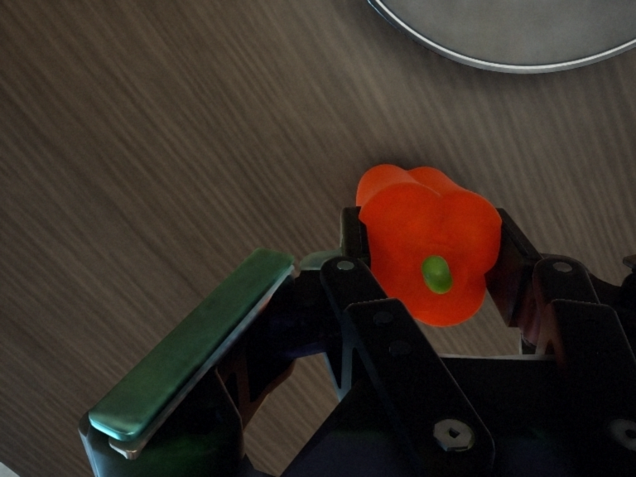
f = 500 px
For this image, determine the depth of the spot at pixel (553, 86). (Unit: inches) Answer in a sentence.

The spot at pixel (553, 86) has a depth from the camera of 7.1 in.

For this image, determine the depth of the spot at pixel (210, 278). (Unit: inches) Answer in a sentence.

The spot at pixel (210, 278) has a depth from the camera of 8.6 in.

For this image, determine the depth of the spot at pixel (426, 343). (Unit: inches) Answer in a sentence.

The spot at pixel (426, 343) has a depth from the camera of 3.6 in.

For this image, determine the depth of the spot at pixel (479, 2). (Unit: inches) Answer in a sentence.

The spot at pixel (479, 2) has a depth from the camera of 6.4 in.

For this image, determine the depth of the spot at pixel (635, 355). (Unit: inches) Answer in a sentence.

The spot at pixel (635, 355) has a depth from the camera of 4.7 in.

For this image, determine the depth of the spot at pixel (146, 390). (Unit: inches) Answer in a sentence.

The spot at pixel (146, 390) has a depth from the camera of 3.2 in.

